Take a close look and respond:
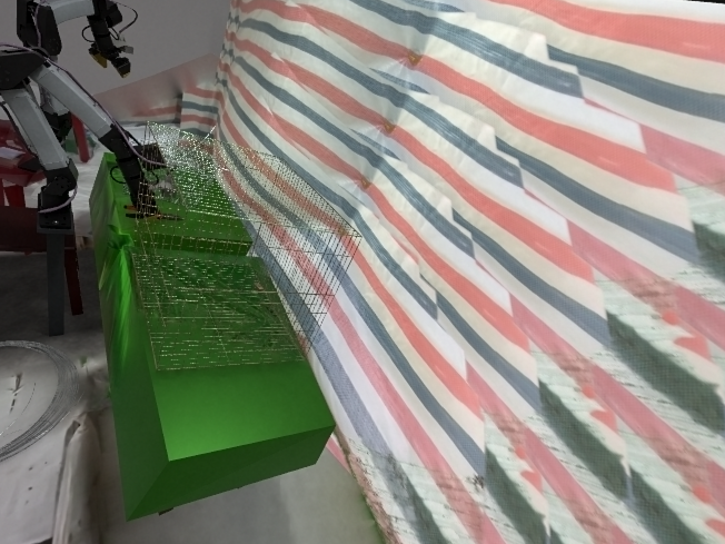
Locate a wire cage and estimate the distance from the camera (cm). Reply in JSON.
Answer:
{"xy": [259, 288], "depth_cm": 99.4}

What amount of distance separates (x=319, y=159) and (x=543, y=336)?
3.758 feet

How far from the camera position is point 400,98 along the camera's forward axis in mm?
1295

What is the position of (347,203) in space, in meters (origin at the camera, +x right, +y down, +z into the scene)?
(-0.072, -0.298, 1.515)

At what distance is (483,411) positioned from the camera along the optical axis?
101.8 centimetres

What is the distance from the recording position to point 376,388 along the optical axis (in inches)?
46.63

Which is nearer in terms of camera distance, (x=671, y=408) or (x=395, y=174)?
(x=671, y=408)

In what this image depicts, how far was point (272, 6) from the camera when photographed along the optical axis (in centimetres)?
171.2

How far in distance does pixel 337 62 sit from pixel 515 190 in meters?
0.95

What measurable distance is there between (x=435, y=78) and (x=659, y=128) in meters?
0.65

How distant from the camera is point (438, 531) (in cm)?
98.8

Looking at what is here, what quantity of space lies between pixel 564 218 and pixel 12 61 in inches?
52.32

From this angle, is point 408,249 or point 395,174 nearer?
point 408,249

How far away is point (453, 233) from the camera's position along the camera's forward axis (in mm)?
1134

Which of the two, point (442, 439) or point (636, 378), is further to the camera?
point (442, 439)

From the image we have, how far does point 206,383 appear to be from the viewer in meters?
0.71

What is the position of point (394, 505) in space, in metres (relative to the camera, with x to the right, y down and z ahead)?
(0.091, 0.705, 1.060)

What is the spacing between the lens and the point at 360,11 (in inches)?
53.29
